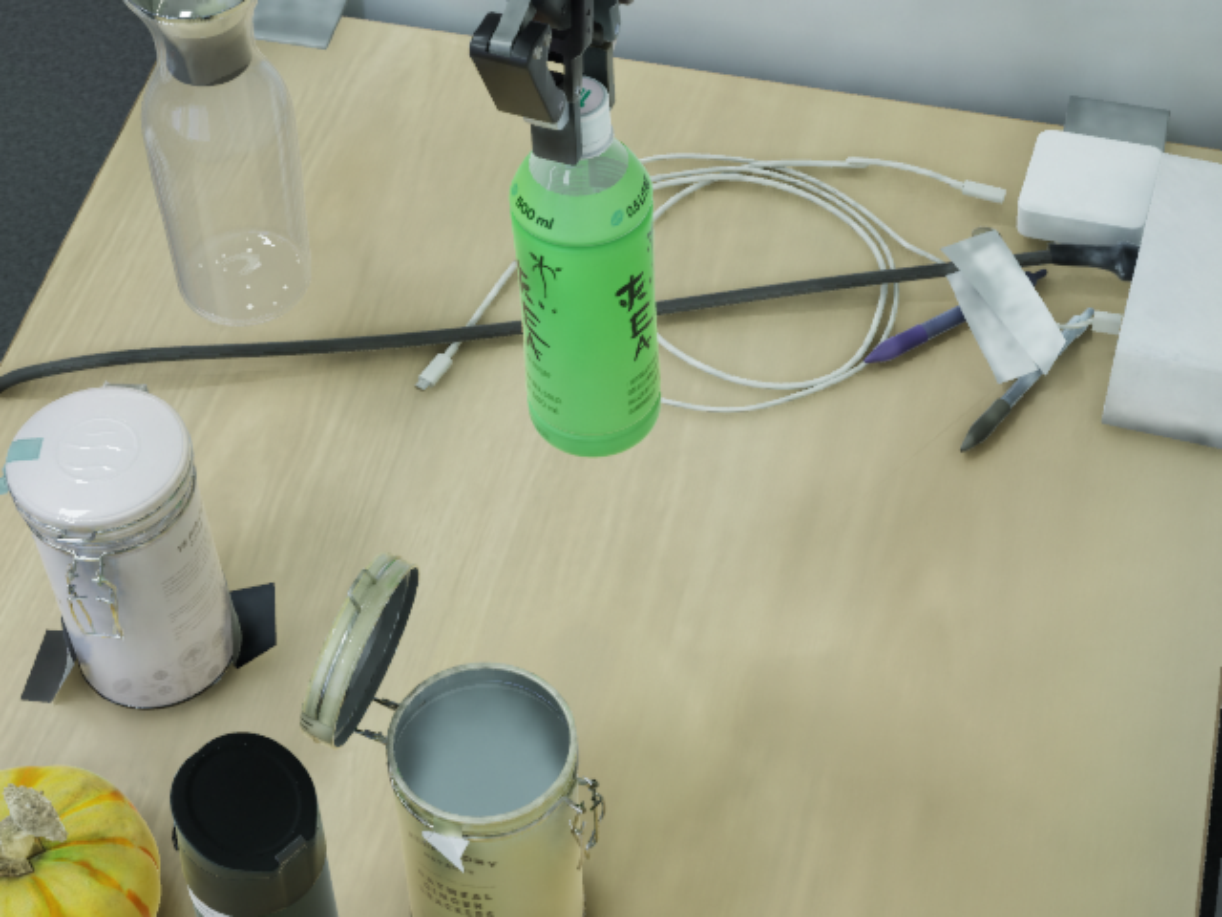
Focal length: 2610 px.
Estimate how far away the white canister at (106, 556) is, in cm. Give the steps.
Physical span ≈ 8.9 cm
Opposite edges: (49, 583), (205, 512)
Span in pixels = sqrt((205 - 49)^2 + (583 - 512)^2) = 171 px
Distance from the camera = focal length * physical span / span in pixels = 2610 * 8.9 / 171 = 135.8 cm
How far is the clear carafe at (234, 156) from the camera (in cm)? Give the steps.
Physical span ≈ 8.7 cm
Opposite edges: (149, 168), (299, 148)
Span in pixels = sqrt((299 - 149)^2 + (168 - 148)^2) = 151 px
Distance from the camera = focal length * physical span / span in pixels = 2610 * 8.7 / 151 = 150.4 cm
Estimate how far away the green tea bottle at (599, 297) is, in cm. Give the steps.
Physical span ≈ 6.3 cm
Opposite edges: (521, 301), (654, 295)
Span in pixels = sqrt((654 - 521)^2 + (301 - 295)^2) = 133 px
Distance from the camera = focal length * physical span / span in pixels = 2610 * 6.3 / 133 = 123.6 cm
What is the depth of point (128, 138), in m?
1.713
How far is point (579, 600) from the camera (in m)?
1.468
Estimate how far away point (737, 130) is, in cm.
170.9
